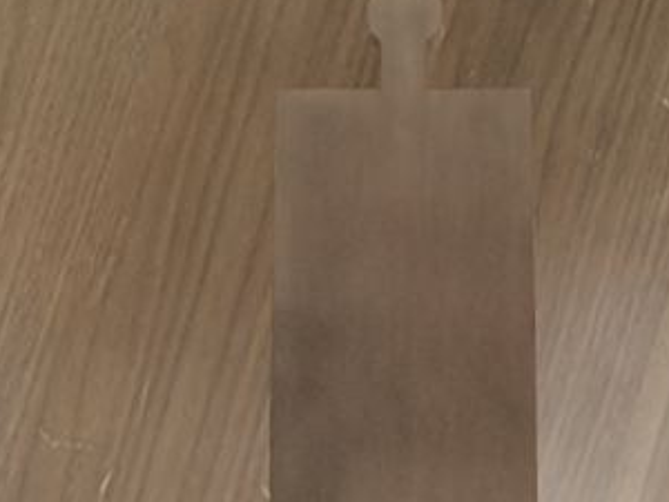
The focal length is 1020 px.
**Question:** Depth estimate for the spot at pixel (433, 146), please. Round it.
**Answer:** 14 centimeters.

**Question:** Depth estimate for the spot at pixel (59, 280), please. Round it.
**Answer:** 35 centimeters.

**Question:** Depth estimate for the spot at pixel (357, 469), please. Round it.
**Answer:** 14 centimeters.

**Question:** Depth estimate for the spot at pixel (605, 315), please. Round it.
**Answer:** 33 centimeters.

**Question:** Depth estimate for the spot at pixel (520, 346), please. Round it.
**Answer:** 14 centimeters.

